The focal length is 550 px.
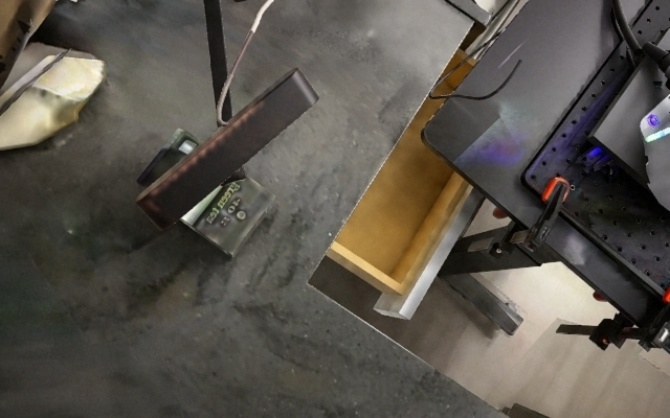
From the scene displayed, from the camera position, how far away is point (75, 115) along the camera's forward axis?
0.700m

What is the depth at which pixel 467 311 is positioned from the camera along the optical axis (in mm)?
1649

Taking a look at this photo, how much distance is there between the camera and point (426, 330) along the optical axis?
1.622 meters

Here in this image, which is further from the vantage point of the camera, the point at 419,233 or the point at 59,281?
the point at 419,233

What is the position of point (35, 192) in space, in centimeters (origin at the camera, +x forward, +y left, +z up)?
(69.0, 37.3, 2.0)

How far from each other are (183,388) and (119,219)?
22.5 centimetres

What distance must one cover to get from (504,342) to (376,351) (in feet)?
3.444

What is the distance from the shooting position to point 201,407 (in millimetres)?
686

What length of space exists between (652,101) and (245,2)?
0.567 meters

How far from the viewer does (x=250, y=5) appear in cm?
76.7

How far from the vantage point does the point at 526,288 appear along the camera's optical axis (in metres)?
1.688

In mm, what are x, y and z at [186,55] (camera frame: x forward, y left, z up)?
(744, 199, 206)

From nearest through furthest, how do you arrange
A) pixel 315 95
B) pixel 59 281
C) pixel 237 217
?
pixel 315 95 → pixel 237 217 → pixel 59 281

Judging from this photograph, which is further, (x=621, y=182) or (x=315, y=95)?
(x=621, y=182)

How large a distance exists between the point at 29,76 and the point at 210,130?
9.00 inches

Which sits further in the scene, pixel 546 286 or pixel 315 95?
pixel 546 286

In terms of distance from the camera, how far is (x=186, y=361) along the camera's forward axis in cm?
69.1

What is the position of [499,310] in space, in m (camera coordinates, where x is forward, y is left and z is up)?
(1.559, -0.463, -0.287)

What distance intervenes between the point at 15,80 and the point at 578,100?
745 millimetres

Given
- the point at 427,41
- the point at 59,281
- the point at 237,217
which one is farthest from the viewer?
the point at 427,41

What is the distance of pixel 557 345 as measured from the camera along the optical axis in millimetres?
1679

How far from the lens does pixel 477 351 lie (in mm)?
1638

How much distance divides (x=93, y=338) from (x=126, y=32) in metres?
0.396
